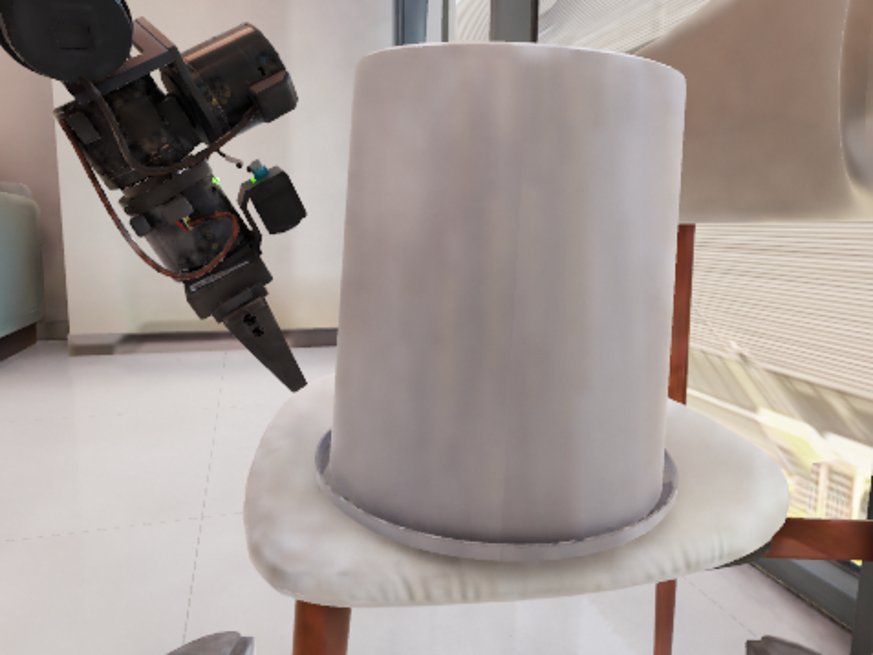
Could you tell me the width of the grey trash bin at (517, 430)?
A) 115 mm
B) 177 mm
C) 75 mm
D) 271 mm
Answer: B) 177 mm
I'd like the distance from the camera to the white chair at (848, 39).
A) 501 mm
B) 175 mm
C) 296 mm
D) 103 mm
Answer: C) 296 mm
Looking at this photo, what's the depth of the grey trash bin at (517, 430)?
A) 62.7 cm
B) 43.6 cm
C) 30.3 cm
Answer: C) 30.3 cm
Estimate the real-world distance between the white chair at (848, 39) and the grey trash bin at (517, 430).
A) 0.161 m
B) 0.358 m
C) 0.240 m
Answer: C) 0.240 m
